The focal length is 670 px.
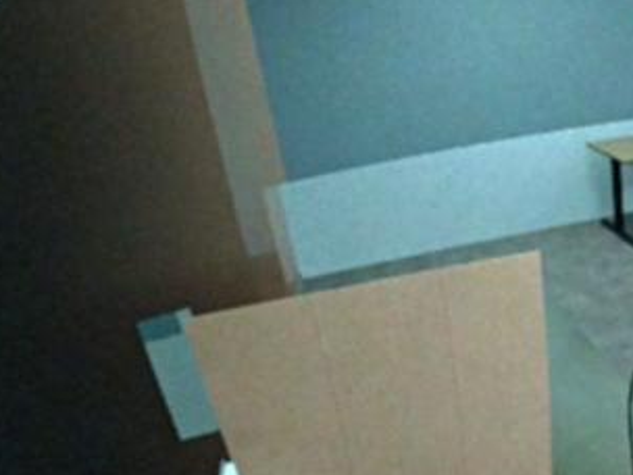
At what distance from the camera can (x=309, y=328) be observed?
1.475 m

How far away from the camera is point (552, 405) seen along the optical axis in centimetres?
211.1

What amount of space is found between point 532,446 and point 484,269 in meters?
0.521

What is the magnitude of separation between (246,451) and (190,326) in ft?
1.199

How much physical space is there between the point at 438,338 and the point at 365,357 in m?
0.172

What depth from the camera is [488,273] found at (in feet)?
4.678

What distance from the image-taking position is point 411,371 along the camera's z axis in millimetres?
1508

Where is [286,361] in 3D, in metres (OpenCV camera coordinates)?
(-0.070, 0.283, 1.503)

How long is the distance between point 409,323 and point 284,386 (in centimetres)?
32.8

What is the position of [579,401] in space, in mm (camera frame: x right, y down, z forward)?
(900, 544, 2094)

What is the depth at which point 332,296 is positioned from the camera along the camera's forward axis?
144.9 centimetres

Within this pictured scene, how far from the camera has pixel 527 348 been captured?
1485 millimetres

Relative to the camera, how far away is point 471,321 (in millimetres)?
1464

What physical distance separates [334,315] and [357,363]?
0.133m

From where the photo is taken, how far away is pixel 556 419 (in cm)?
203.1

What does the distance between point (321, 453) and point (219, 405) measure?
283 millimetres

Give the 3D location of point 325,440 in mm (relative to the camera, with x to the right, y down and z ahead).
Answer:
(21, 496, 1574)

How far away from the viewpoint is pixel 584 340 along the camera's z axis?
2448mm
